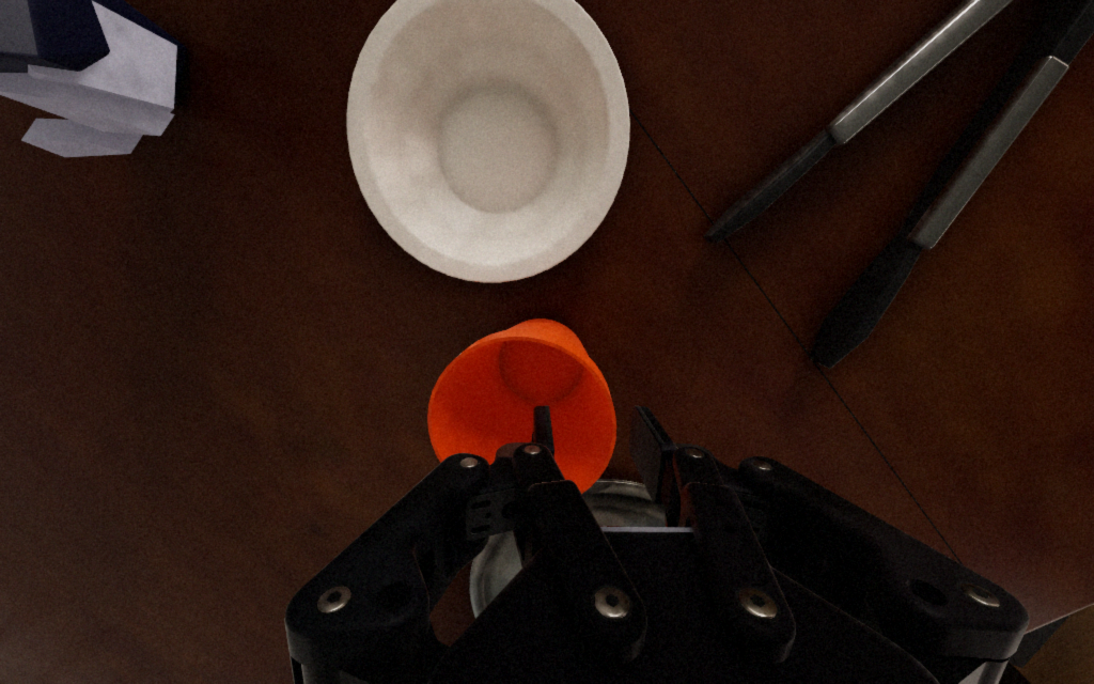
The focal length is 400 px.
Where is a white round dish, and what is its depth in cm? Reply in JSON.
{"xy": [515, 133], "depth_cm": 21.4}
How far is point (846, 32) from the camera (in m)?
0.194
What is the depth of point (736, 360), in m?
0.239
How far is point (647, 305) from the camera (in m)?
0.235
